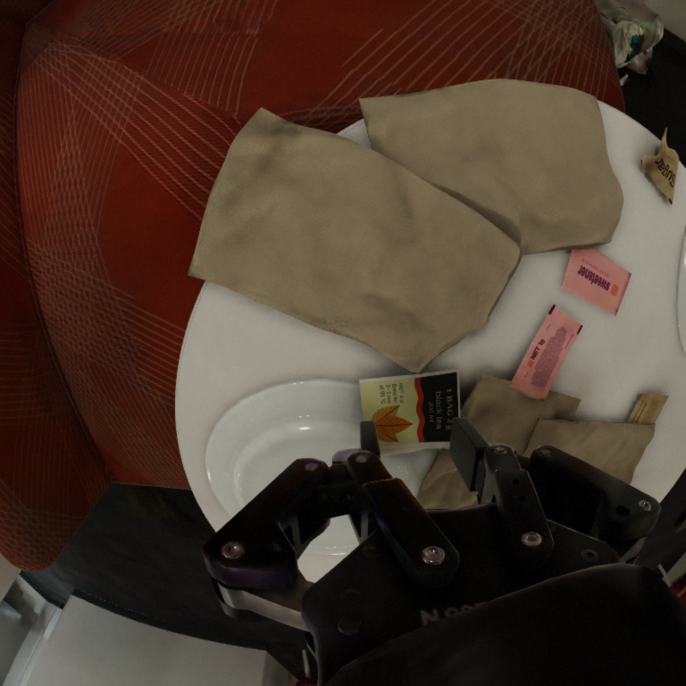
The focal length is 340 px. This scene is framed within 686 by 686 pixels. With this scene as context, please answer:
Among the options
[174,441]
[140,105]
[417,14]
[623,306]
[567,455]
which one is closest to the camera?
[567,455]

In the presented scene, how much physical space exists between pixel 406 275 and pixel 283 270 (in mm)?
67

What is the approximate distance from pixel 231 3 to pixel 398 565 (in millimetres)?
620

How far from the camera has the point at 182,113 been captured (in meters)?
0.358

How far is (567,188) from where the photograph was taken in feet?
0.497

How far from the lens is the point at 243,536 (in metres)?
0.074

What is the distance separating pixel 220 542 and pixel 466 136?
0.680 feet

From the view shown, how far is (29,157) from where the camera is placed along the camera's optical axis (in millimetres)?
359

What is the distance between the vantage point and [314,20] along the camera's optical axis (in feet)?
1.012

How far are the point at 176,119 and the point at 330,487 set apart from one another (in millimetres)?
502

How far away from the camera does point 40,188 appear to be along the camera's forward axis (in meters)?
0.383

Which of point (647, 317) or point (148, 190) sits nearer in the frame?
point (647, 317)

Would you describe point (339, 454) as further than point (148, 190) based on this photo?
No

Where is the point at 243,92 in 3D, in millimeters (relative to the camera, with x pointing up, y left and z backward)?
(337, 134, -350)

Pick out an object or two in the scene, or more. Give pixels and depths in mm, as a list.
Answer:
- beige napkin (393, 296): 182 mm
- pink packet (530, 383): 202 mm
- brown sugar packet (659, 172): 143 mm

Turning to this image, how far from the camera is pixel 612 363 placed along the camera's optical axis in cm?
20.4

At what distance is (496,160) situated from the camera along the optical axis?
15.4 cm

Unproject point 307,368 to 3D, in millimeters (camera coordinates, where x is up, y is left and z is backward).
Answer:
(-16, 22, -207)
